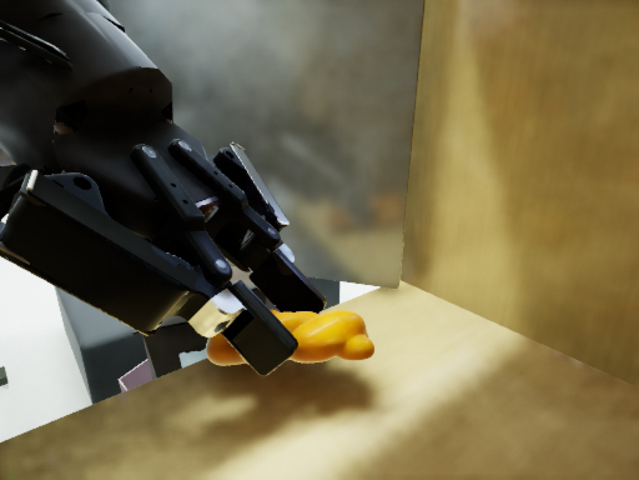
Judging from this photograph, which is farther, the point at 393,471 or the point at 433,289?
the point at 433,289

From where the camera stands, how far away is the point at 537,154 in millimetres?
209

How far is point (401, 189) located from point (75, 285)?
7.29 inches

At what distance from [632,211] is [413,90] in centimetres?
12.4

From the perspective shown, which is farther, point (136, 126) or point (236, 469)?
point (136, 126)

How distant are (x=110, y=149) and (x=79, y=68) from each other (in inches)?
1.21

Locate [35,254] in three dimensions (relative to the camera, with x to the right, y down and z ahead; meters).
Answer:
(-0.091, 0.005, 0.134)

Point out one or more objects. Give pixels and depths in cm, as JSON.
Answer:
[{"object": "orange toy", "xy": [342, 330], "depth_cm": 17.3}]

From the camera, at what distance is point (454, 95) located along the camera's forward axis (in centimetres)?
23.7

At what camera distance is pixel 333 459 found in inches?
6.16

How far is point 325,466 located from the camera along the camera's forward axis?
15.3 cm

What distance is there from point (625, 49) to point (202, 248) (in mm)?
191

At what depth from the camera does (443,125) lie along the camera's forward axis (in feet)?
0.81

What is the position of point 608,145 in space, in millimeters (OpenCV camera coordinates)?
(128, -42, 185)

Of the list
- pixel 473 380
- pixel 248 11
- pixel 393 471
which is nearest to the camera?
pixel 393 471

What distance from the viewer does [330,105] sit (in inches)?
10.02

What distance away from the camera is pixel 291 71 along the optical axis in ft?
0.83

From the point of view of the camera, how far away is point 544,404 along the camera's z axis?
0.606ft
